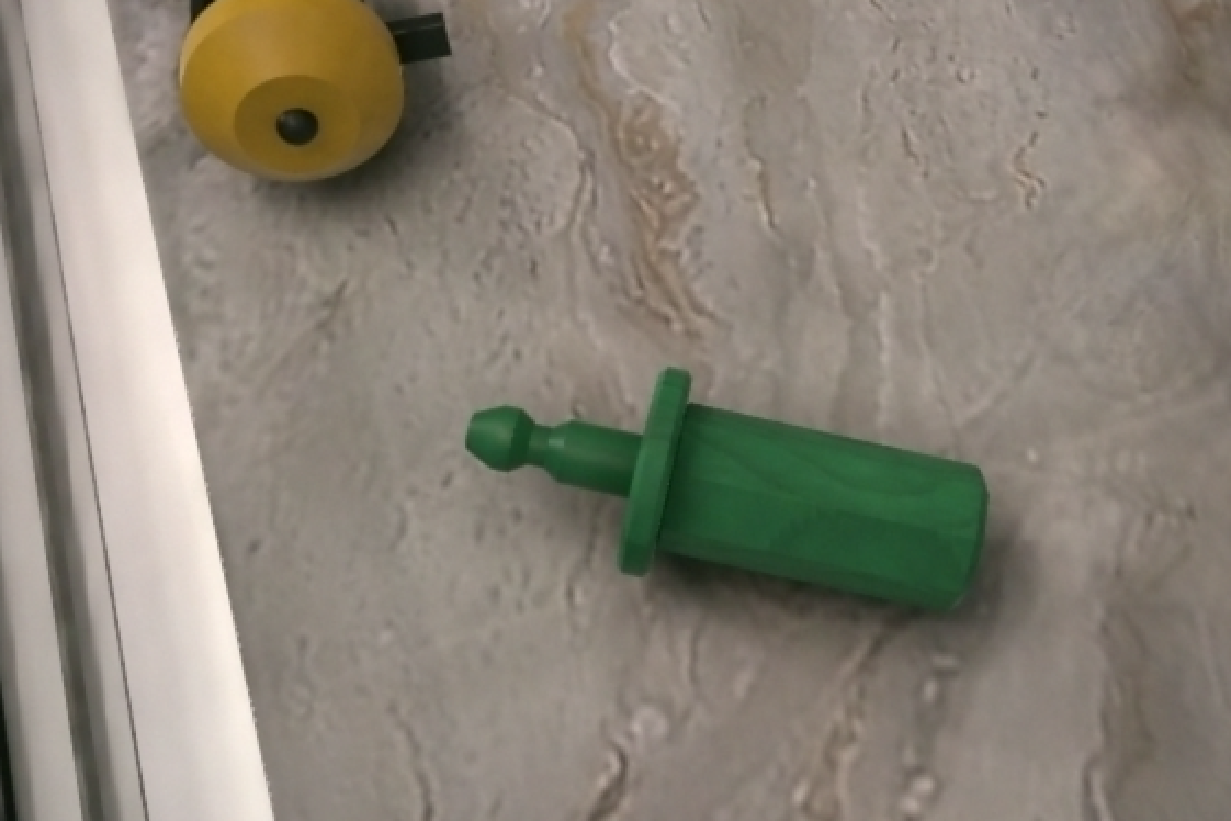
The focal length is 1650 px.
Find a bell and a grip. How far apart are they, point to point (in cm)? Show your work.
Bell: at (306, 12), depth ≈ 26.7 cm
Grip: at (815, 536), depth ≈ 24.1 cm
Offset in the image plane ≈ 11.6 cm
Depth offset = 26.7 − 24.1 = 2.6 cm
Straight-line distance = √(offset in the image plane² + depth offset²) = √(11.6² + 2.6²) = 11.9 cm
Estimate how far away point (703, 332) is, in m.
0.281
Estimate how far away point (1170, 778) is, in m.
0.246
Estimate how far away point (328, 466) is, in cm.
26.7
